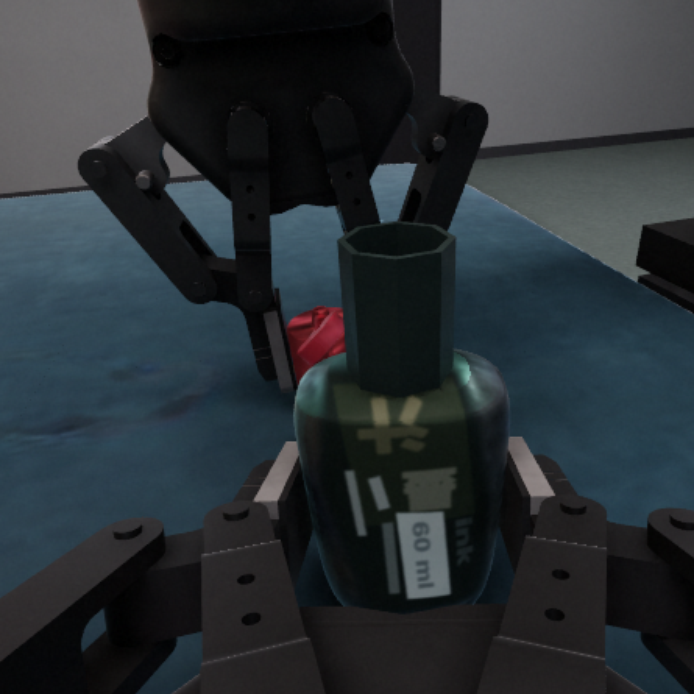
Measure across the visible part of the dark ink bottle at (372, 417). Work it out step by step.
Real size ≈ 4.7 cm
Edge pixels: (293, 417), (509, 417)
Size in the image = 509 - 293 = 216 px
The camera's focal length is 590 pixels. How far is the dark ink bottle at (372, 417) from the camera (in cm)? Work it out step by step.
Distance = focal length * real size / size in the image = 590 * 4.7 / 216 = 12.8 cm
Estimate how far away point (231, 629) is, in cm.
7.3
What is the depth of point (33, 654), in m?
0.080
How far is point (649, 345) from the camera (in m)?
0.283
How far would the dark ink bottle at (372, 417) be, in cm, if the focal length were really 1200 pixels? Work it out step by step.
Distance = focal length * real size / size in the image = 1200 * 4.7 / 216 = 26.1 cm
